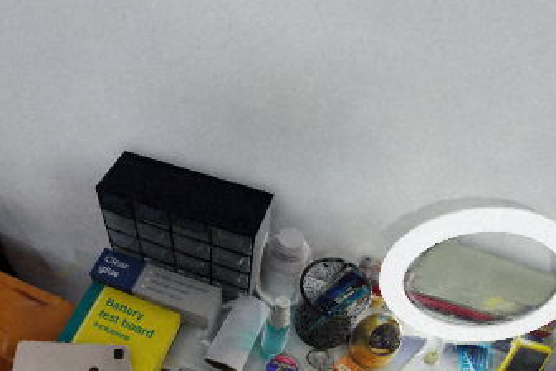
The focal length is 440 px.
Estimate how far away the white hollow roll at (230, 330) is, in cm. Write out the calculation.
True size ≈ 10.6 cm
Edges: (213, 365), (248, 296)
Apparent size = √((248 − 213)² + (365 − 296)²) = 77 px
Distance from the camera = focal length × true size / apparent size = 440 × 10.6 / 77 = 60.6 cm
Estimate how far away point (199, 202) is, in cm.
52.3
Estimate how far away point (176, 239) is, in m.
0.544
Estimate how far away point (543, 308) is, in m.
0.549
